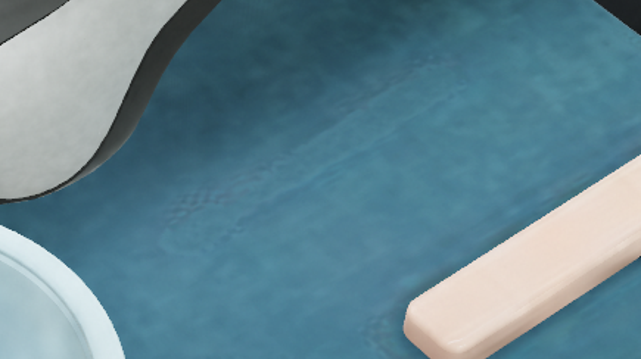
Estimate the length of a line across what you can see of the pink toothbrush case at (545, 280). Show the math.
Actual size ≈ 4.5 cm
Edge pixels: (515, 234), (562, 307)
Size in the image = √((562 − 515)² + (307 − 234)²) = 87 px
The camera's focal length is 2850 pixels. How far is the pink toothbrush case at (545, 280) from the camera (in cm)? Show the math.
Distance from the camera = focal length × actual size / size in the image = 2850 × 4.5 / 87 = 147.4 cm
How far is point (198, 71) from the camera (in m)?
1.54
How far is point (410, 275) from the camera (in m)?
1.44
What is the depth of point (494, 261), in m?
1.42
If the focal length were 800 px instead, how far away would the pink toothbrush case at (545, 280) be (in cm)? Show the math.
Distance from the camera = focal length × actual size / size in the image = 800 × 4.5 / 87 = 41.4 cm
